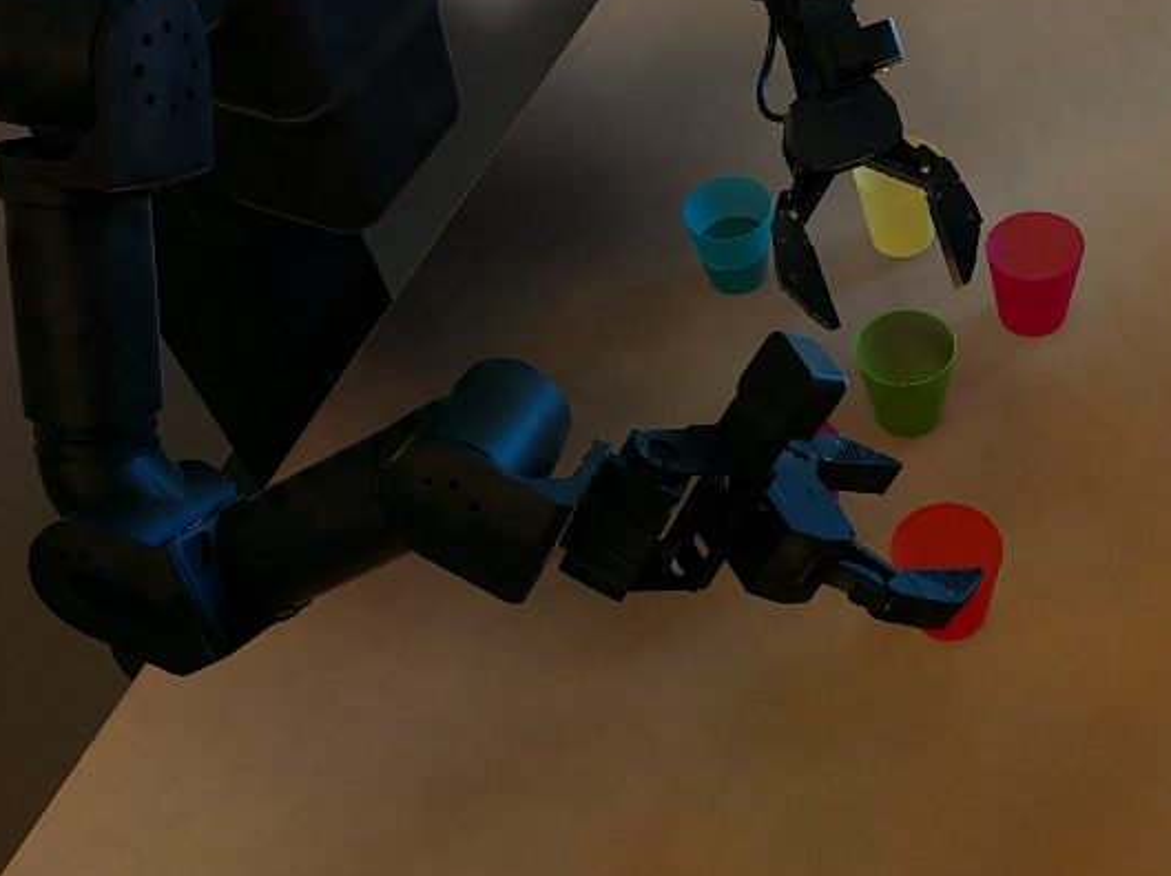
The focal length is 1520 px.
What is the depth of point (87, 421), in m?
0.925
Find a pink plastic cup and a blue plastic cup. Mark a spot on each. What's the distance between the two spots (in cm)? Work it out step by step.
Pink plastic cup: pixel (1034, 246), depth ≈ 125.4 cm
Blue plastic cup: pixel (733, 204), depth ≈ 133.4 cm
Offset across the image ≈ 24.8 cm
Depth offset = 133.4 − 125.4 = 8.0 cm
Straight-line distance = √(offset across the image² + depth offset²) = √(24.8² + 8.0²) = 26.1 cm
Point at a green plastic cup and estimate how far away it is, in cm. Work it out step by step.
Pixel: (919, 361)
Edges: (905, 310), (905, 438)
Size in pixels = 438 − 310 = 128 px
Real size ≈ 10.1 cm
Distance from the camera = focal length × real size ÷ size in pixels = 1520 × 10.1 ÷ 128 = 119.9 cm
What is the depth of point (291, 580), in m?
0.911
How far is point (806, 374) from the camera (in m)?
0.832
